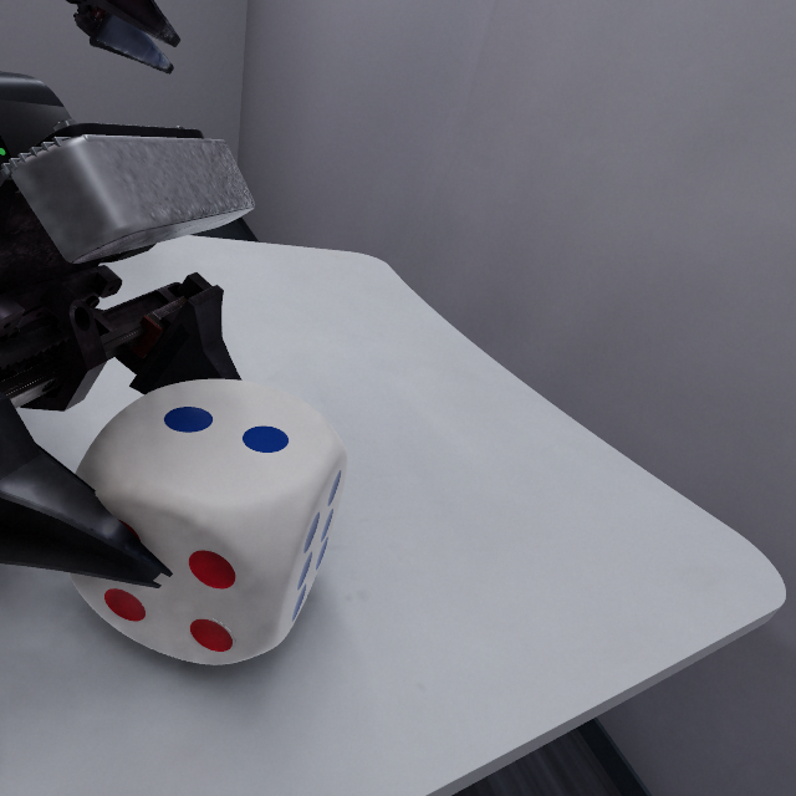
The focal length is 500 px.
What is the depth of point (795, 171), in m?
0.586
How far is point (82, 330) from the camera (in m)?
0.176
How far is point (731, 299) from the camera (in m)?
0.652
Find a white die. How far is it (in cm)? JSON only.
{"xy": [250, 491], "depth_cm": 15.8}
